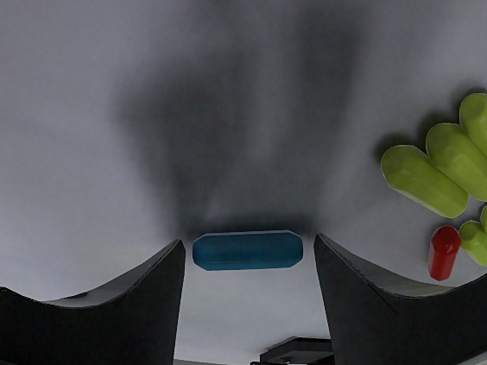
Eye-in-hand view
<question>Distance from the end of the fingers to the spot at <321, 328>, please.</question>
<answer>approximately 19.1 centimeters</answer>
